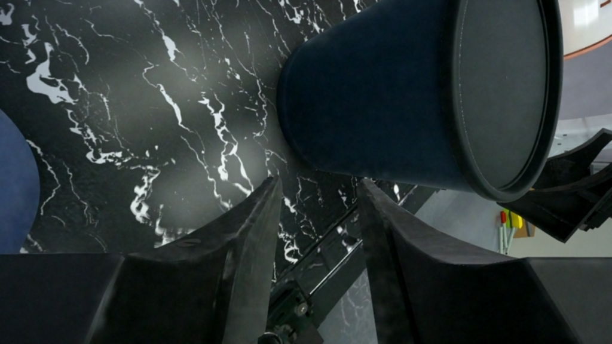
* **farther one between pixel (x=254, y=186) and the dark blue bucket at (x=425, y=65):** pixel (x=254, y=186)
* **camera range to pixel (x=134, y=33):** 31 centimeters
* **depth excess of pixel (x=420, y=95) over pixel (x=18, y=205):** 7 centimeters
* **camera-to-pixel (x=568, y=189) distance:** 31 centimeters
* **camera-to-pixel (x=346, y=277) distance:** 53 centimeters
* **d(the dark blue bucket at (x=425, y=65), pixel (x=522, y=167)):** 19 centimeters
* **pixel (x=522, y=167) depth from viewpoint:** 31 centimeters
